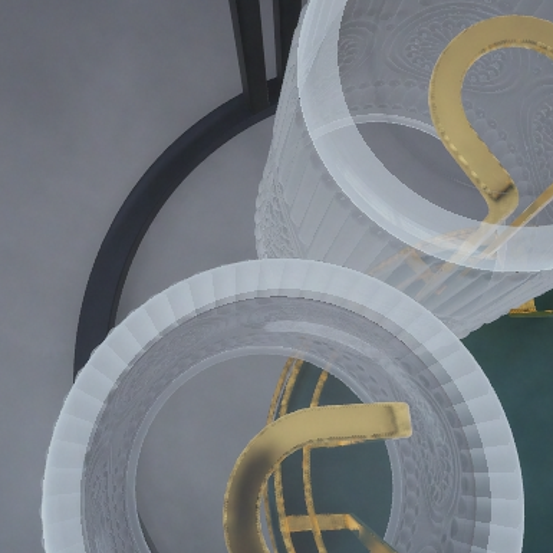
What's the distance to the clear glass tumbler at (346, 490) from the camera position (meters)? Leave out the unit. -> 0.081
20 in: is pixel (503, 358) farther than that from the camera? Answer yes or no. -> no
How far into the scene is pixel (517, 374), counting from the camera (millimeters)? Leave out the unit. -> 249
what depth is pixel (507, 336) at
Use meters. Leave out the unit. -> 0.254
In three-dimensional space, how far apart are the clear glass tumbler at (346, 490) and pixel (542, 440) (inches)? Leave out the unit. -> 7.5
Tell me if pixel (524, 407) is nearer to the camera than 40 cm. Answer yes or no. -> yes
